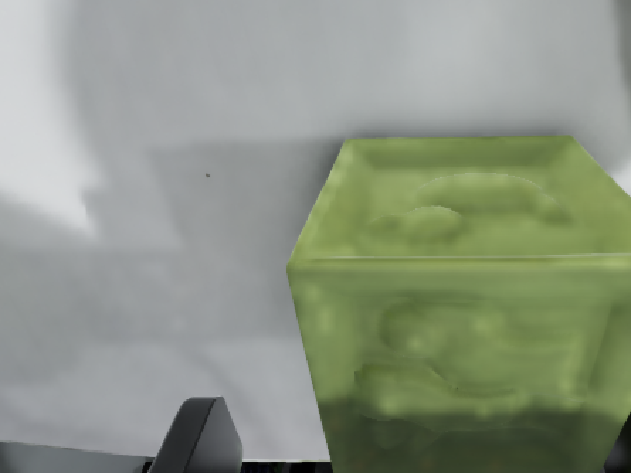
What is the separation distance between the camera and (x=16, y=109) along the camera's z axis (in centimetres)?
11.6

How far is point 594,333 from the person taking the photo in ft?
0.183

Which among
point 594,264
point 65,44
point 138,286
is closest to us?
point 594,264

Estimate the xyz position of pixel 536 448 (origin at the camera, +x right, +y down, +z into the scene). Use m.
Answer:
(0.044, 0.042, 0.072)

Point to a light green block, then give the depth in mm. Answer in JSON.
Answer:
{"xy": [475, 258], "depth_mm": 53}

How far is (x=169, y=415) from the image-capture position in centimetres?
17.2

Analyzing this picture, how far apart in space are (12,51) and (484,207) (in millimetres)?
104

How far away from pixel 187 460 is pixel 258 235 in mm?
64

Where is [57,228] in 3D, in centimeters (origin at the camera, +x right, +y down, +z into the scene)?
(-6.8, 0.0, 13.3)

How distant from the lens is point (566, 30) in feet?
0.271

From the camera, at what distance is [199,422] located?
0.075 metres

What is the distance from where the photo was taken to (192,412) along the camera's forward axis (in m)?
0.077

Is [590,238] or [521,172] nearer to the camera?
[590,238]

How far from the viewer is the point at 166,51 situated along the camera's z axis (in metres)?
0.102

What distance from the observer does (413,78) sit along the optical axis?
9.3 centimetres

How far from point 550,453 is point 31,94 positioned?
136 millimetres

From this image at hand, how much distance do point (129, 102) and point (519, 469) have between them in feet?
0.380

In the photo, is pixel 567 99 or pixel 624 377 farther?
pixel 567 99
